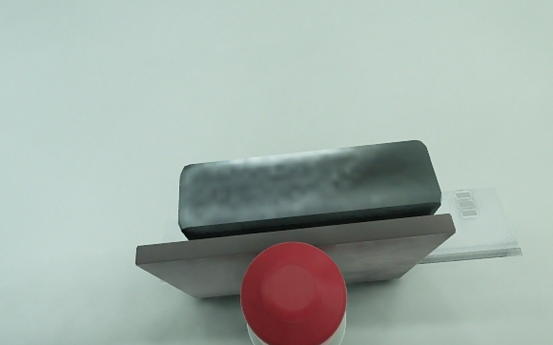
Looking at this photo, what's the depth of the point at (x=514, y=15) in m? 0.460 m
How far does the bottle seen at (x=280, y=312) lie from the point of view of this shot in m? 0.157 m
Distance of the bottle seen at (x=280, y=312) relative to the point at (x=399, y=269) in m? 0.156 m
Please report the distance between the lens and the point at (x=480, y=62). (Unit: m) 0.429 m
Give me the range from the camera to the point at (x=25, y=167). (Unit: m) 0.401 m
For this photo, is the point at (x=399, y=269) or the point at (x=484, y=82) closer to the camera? The point at (x=399, y=269)
